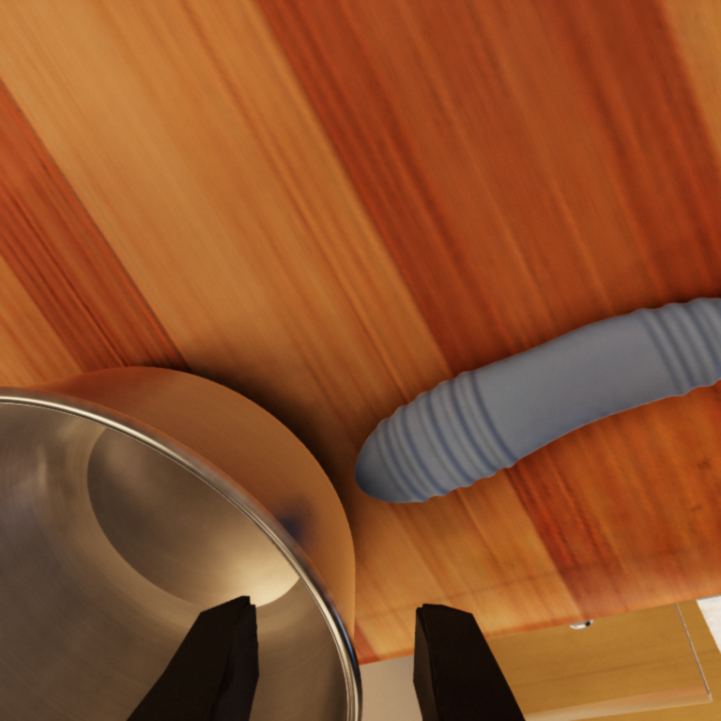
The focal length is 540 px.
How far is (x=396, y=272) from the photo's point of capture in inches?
4.50

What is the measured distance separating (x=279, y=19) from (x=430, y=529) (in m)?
0.116

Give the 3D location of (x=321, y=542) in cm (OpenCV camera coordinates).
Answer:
(-0.8, 3.6, 10.6)

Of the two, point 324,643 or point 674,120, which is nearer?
point 674,120

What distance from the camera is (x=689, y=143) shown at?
0.307 feet

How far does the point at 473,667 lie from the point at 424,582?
43mm

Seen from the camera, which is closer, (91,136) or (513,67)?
(513,67)

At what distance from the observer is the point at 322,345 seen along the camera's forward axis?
125mm

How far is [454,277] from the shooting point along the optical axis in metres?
0.112

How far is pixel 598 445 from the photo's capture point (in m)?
0.118

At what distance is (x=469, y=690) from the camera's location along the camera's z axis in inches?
3.82

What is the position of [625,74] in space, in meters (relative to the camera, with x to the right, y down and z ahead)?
(0.045, -0.048, 0.092)

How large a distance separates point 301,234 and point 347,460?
5.6cm

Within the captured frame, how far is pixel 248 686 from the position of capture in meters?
0.113

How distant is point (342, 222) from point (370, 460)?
5.0cm

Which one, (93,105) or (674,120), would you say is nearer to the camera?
(674,120)

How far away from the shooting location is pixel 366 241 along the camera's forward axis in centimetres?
11.3

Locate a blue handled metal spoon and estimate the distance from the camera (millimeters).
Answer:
(528,412), 108 millimeters
